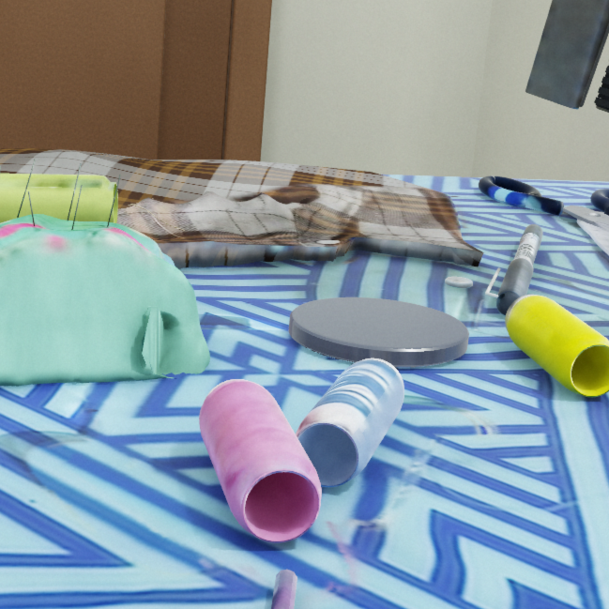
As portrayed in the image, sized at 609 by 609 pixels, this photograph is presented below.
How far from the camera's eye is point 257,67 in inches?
91.23

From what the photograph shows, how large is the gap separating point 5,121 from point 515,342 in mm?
1896

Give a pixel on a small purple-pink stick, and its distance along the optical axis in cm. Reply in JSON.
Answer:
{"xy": [284, 596], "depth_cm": 26.4}

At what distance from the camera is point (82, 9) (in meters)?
2.206

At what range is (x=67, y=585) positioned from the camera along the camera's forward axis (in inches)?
10.68

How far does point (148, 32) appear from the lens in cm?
224.7

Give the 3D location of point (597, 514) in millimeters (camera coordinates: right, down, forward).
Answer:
(75, 54, 329)

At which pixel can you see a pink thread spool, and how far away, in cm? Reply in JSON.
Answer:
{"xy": [264, 485], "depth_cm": 32.1}

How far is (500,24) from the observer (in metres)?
2.409

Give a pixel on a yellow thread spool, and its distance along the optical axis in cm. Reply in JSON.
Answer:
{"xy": [590, 371], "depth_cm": 42.8}

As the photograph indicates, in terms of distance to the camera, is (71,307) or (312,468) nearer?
(312,468)

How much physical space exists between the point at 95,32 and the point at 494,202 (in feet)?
5.269

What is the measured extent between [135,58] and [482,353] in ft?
6.194

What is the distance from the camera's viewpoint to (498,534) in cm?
31.2

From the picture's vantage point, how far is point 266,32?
90.72 inches

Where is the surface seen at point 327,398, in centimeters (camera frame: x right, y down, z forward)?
(0.6, 2.5, 33.9)

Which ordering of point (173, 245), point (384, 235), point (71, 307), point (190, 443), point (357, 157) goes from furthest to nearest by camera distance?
point (357, 157), point (384, 235), point (173, 245), point (71, 307), point (190, 443)

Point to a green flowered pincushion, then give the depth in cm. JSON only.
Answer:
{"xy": [83, 287], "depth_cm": 39.9}

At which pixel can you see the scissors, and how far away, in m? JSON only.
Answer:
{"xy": [605, 236], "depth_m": 0.654}

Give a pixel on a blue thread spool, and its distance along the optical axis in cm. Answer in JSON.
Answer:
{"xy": [328, 435], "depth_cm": 35.3}

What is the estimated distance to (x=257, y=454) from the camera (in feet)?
0.963

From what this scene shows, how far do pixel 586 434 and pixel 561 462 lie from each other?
0.026 metres

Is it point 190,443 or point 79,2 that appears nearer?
point 190,443
